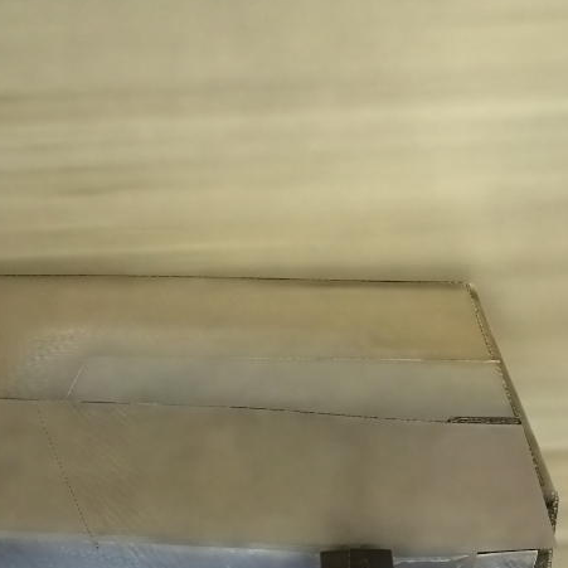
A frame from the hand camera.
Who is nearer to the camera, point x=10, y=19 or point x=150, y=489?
point x=150, y=489
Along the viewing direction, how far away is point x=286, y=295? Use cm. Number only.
25.8
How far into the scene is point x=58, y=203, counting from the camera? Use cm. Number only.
26.8
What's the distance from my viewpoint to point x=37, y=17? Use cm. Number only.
25.1
